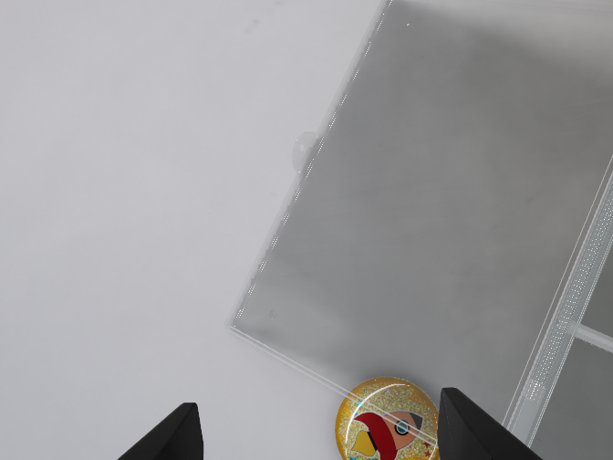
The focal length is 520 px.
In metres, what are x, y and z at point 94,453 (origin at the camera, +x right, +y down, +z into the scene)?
(-0.096, 0.101, 0.236)

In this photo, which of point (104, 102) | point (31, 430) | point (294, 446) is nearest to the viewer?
point (294, 446)

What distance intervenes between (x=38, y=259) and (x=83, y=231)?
2.6 centimetres

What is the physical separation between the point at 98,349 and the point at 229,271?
7.2 centimetres

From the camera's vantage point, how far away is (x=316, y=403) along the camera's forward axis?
0.738ft

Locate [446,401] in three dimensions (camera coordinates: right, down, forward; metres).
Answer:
(0.027, 0.033, 0.099)

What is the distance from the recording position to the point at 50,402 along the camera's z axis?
0.244 m

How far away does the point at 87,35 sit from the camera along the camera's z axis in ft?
0.933

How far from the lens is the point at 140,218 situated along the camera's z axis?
10.11 inches

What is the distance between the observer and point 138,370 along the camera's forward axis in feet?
0.790

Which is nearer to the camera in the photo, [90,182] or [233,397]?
[233,397]

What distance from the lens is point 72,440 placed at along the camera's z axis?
0.239 m

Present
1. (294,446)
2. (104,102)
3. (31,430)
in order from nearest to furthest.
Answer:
(294,446) → (31,430) → (104,102)

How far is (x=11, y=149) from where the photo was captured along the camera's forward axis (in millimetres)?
277

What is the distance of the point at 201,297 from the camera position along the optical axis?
9.58 inches

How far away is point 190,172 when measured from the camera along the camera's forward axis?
0.258 meters

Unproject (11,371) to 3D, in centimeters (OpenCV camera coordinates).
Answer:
(-14.1, 6.7, 25.1)

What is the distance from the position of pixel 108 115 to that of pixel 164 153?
3.9 centimetres

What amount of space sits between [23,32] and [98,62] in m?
0.051

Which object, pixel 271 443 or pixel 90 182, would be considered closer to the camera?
pixel 271 443

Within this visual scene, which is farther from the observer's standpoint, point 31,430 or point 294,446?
point 31,430

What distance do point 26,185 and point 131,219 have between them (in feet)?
0.203
